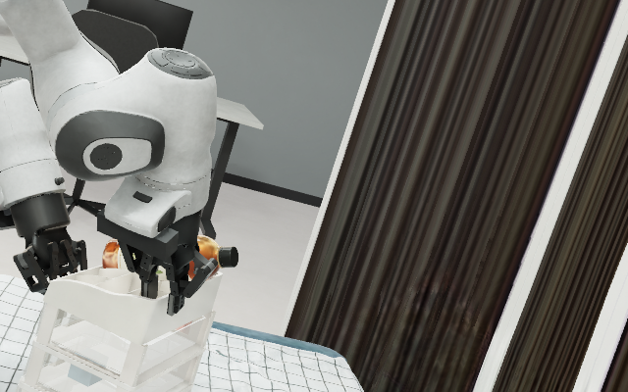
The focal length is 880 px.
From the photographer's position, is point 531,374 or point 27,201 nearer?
point 27,201

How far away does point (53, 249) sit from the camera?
1236 mm

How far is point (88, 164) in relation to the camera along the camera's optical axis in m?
0.90

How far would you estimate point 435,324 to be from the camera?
195.2cm

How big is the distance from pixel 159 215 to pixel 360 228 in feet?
3.55

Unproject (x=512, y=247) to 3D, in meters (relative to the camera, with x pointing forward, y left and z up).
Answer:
(1.875, -0.422, -0.109)

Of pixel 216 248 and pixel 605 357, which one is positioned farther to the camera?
pixel 605 357

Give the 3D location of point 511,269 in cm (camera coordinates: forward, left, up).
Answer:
(188.0, -42.1, -15.8)

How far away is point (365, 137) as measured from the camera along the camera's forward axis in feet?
6.50

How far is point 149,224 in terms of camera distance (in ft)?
3.09

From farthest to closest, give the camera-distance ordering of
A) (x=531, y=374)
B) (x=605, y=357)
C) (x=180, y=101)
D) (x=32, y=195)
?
(x=531, y=374), (x=605, y=357), (x=32, y=195), (x=180, y=101)

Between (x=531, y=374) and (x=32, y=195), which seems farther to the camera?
(x=531, y=374)

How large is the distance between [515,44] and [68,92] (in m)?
1.17

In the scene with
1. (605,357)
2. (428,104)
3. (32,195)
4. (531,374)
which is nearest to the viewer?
(32,195)

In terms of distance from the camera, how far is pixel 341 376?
5.676 ft

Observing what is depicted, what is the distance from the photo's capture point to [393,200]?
6.431 feet

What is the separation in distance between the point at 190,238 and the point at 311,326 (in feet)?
3.49

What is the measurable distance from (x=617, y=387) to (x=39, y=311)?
980mm

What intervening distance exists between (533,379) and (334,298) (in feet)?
1.75

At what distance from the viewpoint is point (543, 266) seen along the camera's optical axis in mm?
1815

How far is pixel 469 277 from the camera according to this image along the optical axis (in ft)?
6.28

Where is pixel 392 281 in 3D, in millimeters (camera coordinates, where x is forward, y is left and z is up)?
(1975, -175, -192)

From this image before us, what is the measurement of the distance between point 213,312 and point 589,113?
92.1 cm
